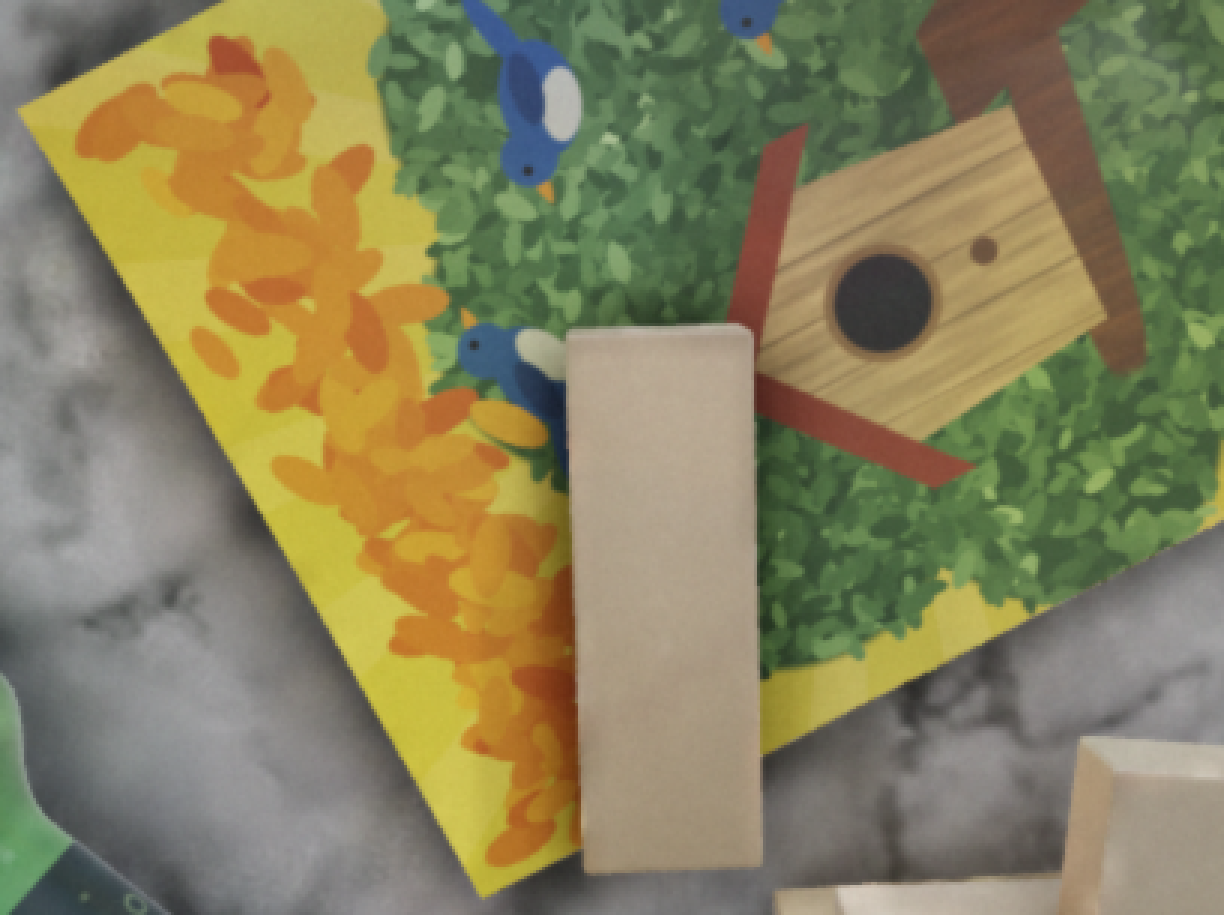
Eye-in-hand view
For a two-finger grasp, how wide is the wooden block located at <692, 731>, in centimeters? Just about 2.5 cm.
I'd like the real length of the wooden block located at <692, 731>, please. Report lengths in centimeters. Somewhere around 7.5 cm.
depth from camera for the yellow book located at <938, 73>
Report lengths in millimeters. 218 mm from the camera.
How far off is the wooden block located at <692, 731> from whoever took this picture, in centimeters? That's 21.3 cm.
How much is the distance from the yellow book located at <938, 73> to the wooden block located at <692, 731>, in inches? ~3.8 in
